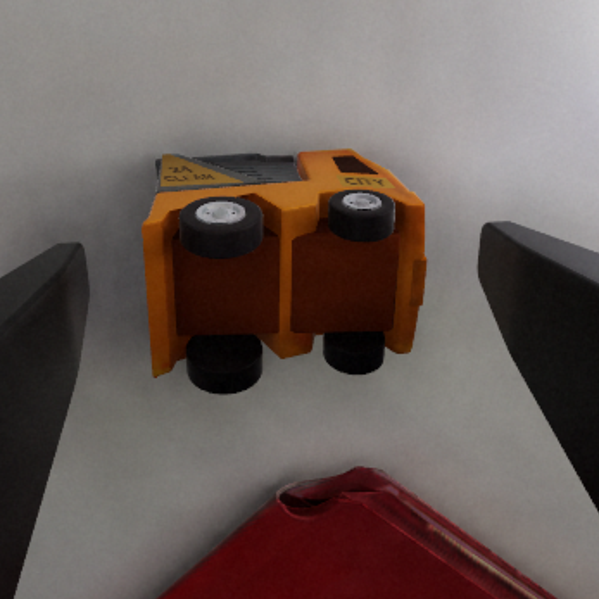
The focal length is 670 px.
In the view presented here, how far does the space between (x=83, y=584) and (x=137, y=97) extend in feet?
0.411

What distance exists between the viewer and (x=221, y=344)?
0.110 metres

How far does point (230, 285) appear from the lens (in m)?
0.106

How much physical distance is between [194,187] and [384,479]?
0.091 metres

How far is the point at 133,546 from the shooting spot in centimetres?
17.3

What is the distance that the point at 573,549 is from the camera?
0.187 m

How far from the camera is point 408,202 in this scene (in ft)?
0.336

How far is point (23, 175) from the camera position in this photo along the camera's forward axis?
0.389ft

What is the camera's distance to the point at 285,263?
10.4 centimetres

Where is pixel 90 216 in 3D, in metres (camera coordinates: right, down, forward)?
(-0.040, -0.016, 0.125)

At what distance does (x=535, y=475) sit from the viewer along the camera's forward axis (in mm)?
173

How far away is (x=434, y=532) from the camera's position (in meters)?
0.175

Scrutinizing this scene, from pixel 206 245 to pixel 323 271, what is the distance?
0.070 feet

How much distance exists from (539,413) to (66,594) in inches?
4.79

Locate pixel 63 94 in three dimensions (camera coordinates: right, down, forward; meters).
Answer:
(-0.042, -0.036, 0.111)

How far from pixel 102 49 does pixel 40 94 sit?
1.4 centimetres

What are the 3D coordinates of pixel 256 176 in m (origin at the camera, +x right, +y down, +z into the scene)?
(-0.008, -0.022, 0.114)
